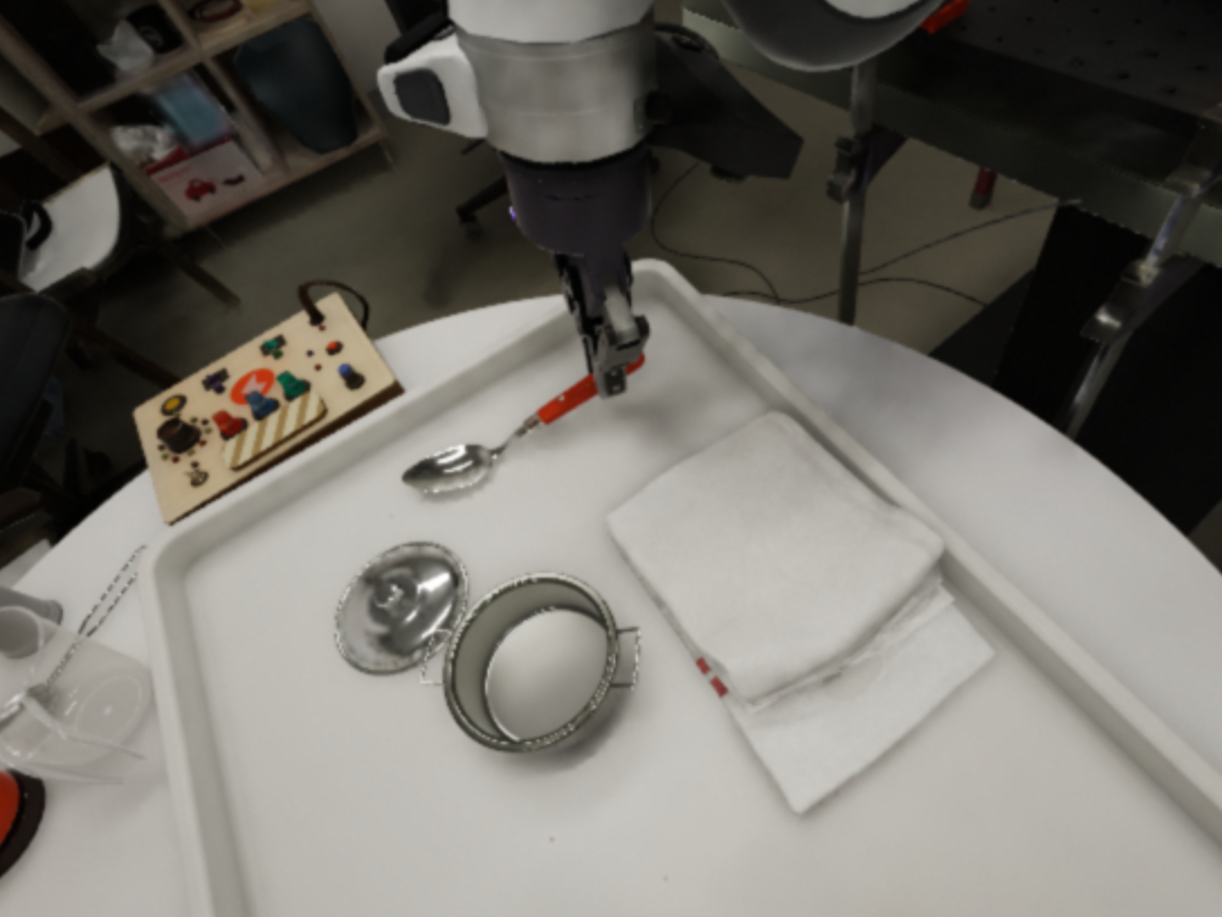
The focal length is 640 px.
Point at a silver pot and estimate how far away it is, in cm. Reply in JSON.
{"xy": [537, 650], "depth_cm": 38.9}
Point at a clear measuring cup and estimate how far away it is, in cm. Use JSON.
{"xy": [81, 720], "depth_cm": 37.9}
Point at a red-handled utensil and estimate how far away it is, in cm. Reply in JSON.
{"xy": [448, 473], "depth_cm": 47.1}
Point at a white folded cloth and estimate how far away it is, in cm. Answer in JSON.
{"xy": [778, 506], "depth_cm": 39.4}
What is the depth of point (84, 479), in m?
1.457
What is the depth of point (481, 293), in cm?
175.3
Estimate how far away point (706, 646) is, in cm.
34.6
